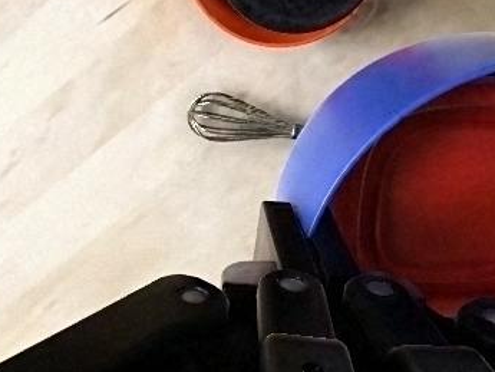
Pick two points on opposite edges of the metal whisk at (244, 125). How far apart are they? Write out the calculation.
Real size ≈ 4.5 cm
Opposite edges: (188, 107), (283, 139)
Size in the image = sqrt((283 - 188)^2 + (139 - 107)^2) = 100 px
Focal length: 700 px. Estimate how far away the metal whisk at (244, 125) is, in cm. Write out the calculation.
Depth = focal length * real size / size in the image = 700 * 4.5 / 100 = 31.5 cm
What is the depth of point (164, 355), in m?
0.106
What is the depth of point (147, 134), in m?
0.328
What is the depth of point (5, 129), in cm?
32.9
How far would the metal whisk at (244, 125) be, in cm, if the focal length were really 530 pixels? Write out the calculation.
Depth = focal length * real size / size in the image = 530 * 4.5 / 100 = 23.9 cm
